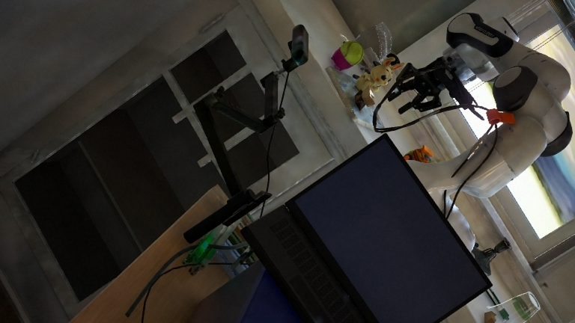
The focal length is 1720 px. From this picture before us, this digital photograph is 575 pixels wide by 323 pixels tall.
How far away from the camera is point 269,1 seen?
4.318 metres

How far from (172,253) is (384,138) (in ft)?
1.595

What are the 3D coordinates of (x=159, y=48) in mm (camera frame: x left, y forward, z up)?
(331, 4458, 295)

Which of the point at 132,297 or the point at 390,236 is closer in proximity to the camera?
the point at 132,297

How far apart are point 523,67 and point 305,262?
74.0cm

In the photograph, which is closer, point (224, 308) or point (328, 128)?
point (224, 308)

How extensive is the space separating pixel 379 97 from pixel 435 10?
0.295 metres

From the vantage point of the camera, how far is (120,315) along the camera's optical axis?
3.093 meters

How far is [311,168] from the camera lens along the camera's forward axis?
14.105 ft

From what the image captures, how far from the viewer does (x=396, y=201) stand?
11.103ft

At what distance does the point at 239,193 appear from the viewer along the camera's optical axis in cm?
351.4

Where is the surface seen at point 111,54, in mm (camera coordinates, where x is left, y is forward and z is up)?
(455, 4431, 275)

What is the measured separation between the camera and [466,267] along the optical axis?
3.375m

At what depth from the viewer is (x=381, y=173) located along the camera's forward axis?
3.387m

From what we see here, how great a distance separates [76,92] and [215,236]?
1.052 meters

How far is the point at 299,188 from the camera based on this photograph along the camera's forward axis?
14.205 feet

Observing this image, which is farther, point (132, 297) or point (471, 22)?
point (471, 22)
